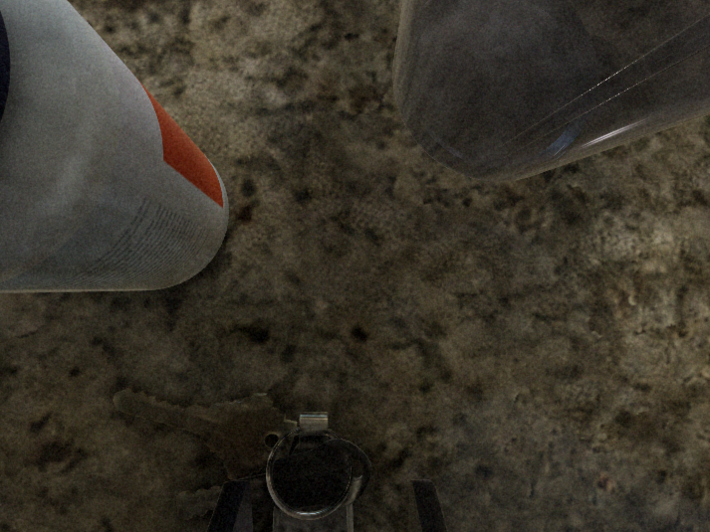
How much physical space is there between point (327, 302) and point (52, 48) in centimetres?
10.1

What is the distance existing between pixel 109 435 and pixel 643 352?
0.585ft

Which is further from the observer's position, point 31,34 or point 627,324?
point 627,324

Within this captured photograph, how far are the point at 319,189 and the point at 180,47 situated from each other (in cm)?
6.6

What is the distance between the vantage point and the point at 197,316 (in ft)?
0.45

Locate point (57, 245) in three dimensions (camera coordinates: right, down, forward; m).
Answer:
(-0.042, -0.003, 0.060)

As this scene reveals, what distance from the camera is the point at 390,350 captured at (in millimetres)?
142

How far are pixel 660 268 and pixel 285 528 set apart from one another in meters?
0.15

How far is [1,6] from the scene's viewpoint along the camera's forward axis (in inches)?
2.02

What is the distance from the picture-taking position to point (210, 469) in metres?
0.14

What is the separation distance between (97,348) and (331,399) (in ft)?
0.25

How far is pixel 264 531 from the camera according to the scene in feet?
0.45

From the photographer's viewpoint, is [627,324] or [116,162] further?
[627,324]

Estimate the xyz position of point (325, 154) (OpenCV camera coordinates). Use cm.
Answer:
(-1.0, -3.7, 14.3)

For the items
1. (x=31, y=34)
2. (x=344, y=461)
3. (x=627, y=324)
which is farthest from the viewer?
(x=627, y=324)

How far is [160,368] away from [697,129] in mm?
201

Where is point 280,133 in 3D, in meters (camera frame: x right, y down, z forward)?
(-0.025, -0.044, 0.143)

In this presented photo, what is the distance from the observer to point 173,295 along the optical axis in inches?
5.40

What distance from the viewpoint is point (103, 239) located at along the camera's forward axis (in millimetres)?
69

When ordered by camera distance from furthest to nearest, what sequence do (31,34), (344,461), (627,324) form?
(627,324) > (344,461) > (31,34)

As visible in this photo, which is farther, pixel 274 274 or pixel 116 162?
pixel 274 274

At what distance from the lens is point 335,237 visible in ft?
0.47

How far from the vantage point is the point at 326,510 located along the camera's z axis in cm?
12.1
